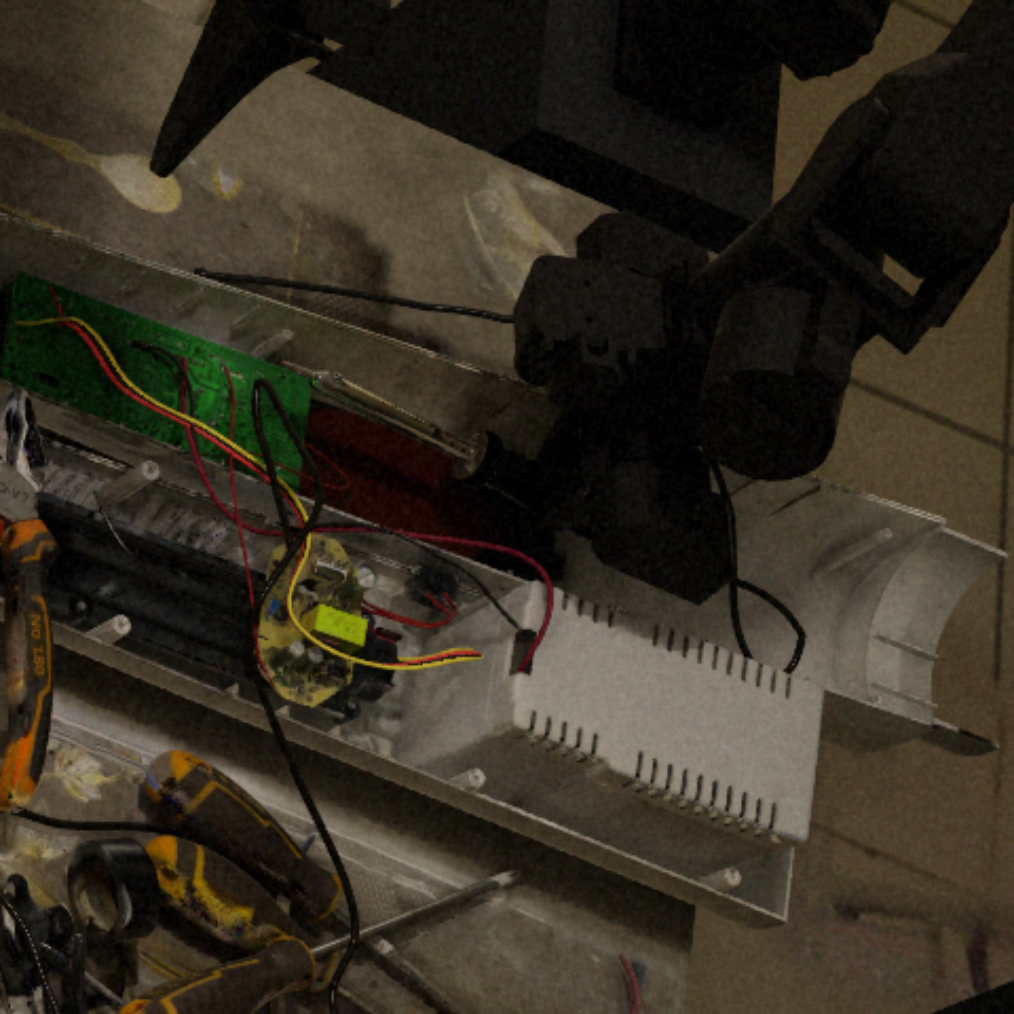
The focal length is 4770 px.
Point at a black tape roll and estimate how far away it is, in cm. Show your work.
Position in the image: (136, 886)
Endpoints: (114, 836), (114, 944)
Apparent size = 944 − 836 = 108 px
Real size ≈ 4.4 cm
Depth = focal length × real size ÷ apparent size = 4770 × 4.4 ÷ 108 = 194.3 cm
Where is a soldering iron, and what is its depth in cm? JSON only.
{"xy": [478, 461], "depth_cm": 207.3}
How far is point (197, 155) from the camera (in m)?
2.138
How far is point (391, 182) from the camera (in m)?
2.197
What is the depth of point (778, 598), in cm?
223.2
